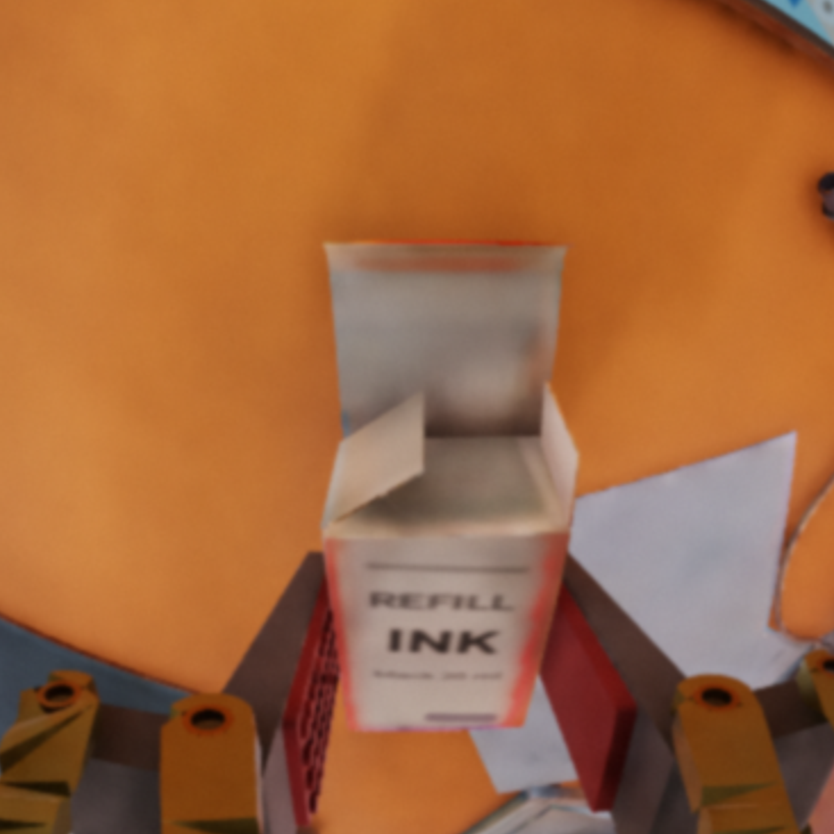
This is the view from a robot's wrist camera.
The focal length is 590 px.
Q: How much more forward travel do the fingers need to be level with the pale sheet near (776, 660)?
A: Still 9.9 centimetres.
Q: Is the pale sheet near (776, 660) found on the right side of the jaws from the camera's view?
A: Yep.
